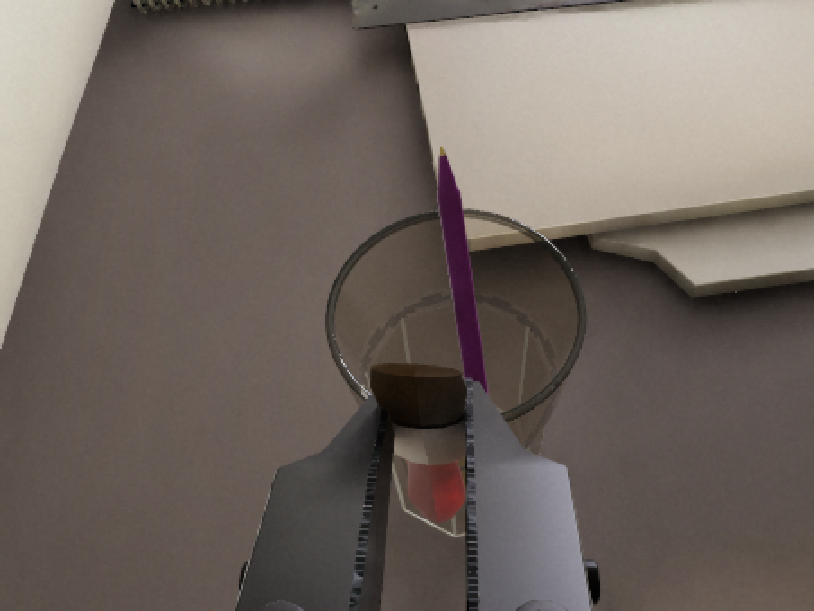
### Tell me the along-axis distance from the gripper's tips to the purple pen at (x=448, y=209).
about 7.0 inches

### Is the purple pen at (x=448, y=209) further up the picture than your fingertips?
yes

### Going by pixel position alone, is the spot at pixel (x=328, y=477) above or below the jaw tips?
below

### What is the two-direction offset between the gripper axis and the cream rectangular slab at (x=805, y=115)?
right: 7.6 inches, then down: 2.0 inches

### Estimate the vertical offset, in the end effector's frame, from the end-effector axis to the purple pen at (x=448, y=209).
down: 1.4 inches

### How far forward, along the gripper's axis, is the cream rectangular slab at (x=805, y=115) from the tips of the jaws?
about 14.2 inches

